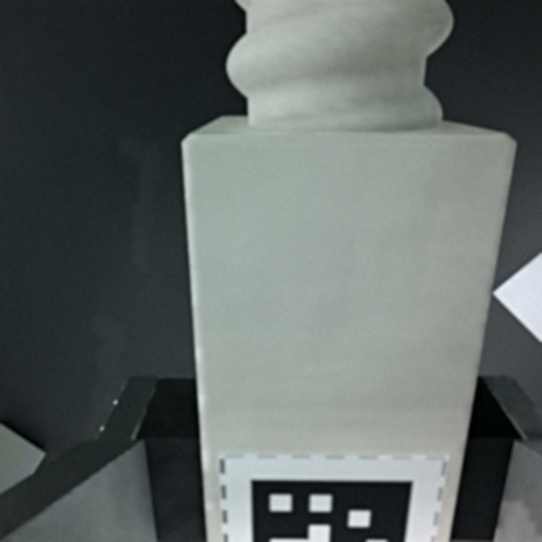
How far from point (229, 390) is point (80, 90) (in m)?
0.11

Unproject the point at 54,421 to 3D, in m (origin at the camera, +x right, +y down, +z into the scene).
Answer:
(-0.075, 0.052, 0.170)

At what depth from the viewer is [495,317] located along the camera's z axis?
0.15 meters

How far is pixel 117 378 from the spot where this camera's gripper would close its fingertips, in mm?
100

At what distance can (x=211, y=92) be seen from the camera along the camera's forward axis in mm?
129

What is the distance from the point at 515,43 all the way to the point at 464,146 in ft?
0.33

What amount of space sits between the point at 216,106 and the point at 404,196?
0.311 feet

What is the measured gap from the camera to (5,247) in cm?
14.6

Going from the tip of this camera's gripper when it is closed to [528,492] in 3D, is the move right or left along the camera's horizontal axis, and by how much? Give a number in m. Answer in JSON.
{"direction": "right", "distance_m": 0.025}

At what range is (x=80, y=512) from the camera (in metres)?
0.06

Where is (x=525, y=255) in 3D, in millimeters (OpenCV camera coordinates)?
(75, -5, 143)

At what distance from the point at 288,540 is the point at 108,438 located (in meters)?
0.03

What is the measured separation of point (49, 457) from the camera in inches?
6.92

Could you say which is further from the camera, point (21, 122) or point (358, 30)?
point (21, 122)

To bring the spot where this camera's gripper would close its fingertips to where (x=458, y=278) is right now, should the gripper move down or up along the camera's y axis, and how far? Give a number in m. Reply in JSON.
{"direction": "up", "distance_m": 0.023}

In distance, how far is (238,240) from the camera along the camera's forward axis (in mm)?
49

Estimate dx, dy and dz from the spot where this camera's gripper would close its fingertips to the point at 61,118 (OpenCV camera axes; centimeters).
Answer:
(-6.4, -6.5, 5.0)

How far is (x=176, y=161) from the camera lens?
0.14m

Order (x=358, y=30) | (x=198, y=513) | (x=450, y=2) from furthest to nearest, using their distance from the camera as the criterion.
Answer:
(x=450, y=2) > (x=198, y=513) > (x=358, y=30)

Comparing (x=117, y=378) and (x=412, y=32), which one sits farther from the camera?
(x=117, y=378)

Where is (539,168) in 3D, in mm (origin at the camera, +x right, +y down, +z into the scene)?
(73, -28, 134)

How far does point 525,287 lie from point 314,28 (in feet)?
0.42

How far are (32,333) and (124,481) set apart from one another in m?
0.11

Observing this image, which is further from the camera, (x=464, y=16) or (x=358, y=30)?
(x=464, y=16)

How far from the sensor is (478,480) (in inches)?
2.56

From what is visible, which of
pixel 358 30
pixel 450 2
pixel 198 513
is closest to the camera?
pixel 358 30

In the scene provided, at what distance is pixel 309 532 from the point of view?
0.203 ft
